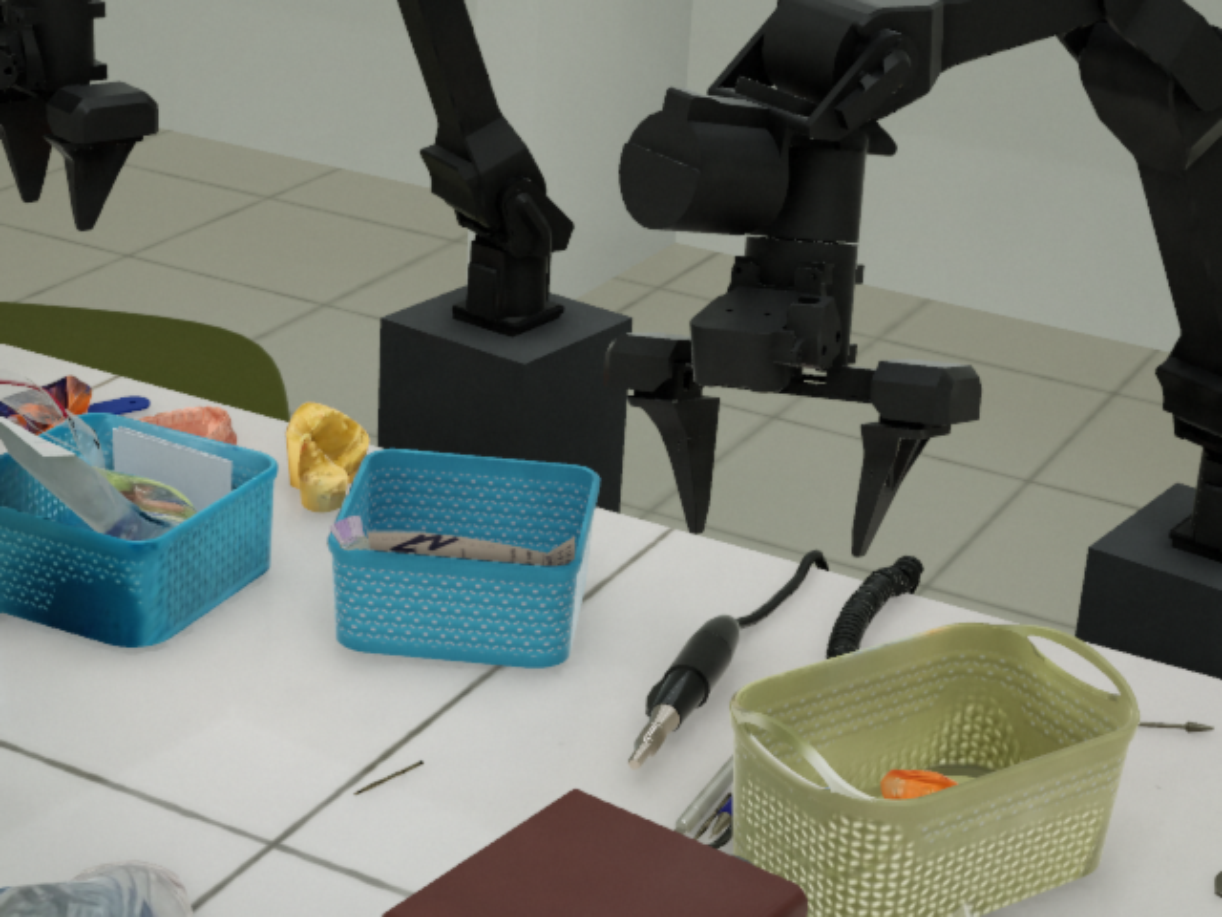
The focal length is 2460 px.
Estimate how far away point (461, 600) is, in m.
1.370
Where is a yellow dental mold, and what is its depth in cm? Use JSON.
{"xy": [333, 463], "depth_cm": 157.0}
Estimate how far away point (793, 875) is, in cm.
117.0
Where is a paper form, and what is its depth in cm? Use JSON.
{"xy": [463, 547], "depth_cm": 135.3}
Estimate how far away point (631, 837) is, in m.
1.064
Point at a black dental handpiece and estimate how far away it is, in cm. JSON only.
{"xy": [694, 679], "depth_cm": 134.3}
